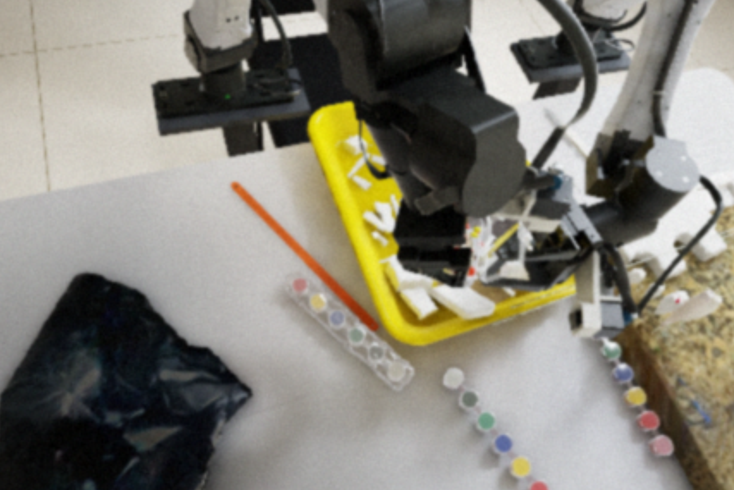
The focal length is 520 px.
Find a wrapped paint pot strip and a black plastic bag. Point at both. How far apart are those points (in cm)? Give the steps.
Wrapped paint pot strip: at (330, 313), depth ≈ 65.3 cm
Black plastic bag: at (66, 470), depth ≈ 52.4 cm
Difference in the image plane ≈ 28.5 cm
Depth difference = 65.3 - 52.4 = 12.9 cm
Distance = √(difference in the image plane² + depth difference²) = √(28.5² + 12.9²) = 31.3 cm
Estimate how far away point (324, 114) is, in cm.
78.0
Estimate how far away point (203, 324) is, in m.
0.650
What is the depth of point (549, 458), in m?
0.632
